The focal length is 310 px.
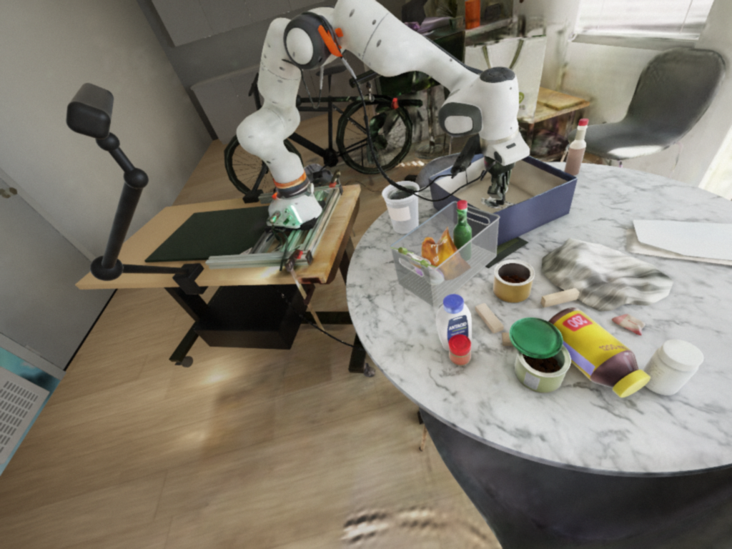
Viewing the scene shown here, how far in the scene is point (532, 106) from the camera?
2048 mm

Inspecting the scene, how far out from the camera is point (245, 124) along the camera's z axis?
2.942 ft

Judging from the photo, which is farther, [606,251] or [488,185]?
[488,185]

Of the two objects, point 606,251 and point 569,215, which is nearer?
point 606,251

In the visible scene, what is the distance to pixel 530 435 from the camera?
52.3 centimetres

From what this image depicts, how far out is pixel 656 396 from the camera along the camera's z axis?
52.3 centimetres

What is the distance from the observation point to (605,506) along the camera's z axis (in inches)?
24.52

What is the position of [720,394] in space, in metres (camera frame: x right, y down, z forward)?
(0.582, 0.198, 0.505)

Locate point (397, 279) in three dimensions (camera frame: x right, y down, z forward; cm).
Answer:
(8.8, 1.5, 86.9)

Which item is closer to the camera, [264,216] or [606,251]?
[606,251]

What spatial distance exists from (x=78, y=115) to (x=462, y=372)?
681 mm

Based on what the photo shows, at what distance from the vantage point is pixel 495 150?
0.728 metres

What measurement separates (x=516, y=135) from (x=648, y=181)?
54.6cm

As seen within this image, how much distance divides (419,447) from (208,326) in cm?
116.4

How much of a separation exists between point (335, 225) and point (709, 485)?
1116mm

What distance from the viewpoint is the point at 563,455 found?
1.617 ft

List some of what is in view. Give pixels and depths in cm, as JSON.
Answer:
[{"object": "chair", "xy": [643, 125], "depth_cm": 171.4}, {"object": "pale green container", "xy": [534, 372], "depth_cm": 53.5}, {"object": "open can", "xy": [516, 291], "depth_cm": 69.6}, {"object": "yellow bottle", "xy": [579, 334], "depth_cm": 55.4}, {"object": "clear storage container", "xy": [472, 264], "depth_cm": 78.2}, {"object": "striped cloth", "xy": [580, 259], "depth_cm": 70.9}]

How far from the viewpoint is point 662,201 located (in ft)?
2.817
